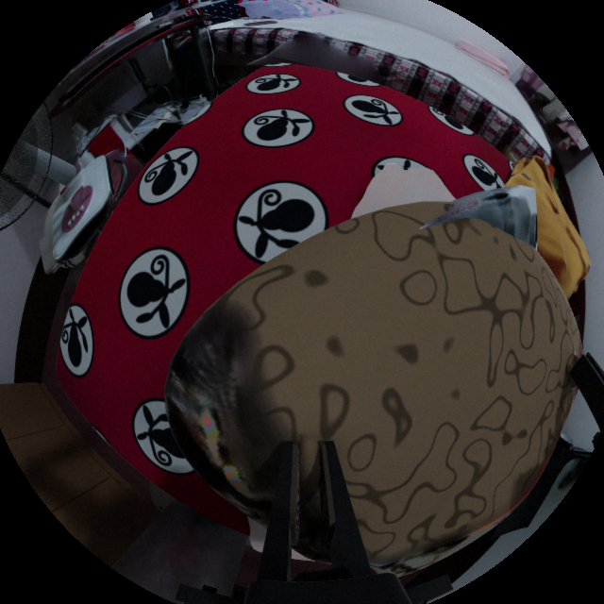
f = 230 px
Need depth of the folded denim garment at (518, 213) from the camera.
approx. 0.122 m
Tell me how far into the scene the electric fan at (81, 194) sits, measured from the camera.
approx. 0.338 m
How far into the scene is point (341, 436), counting from the camera?
approx. 0.104 m
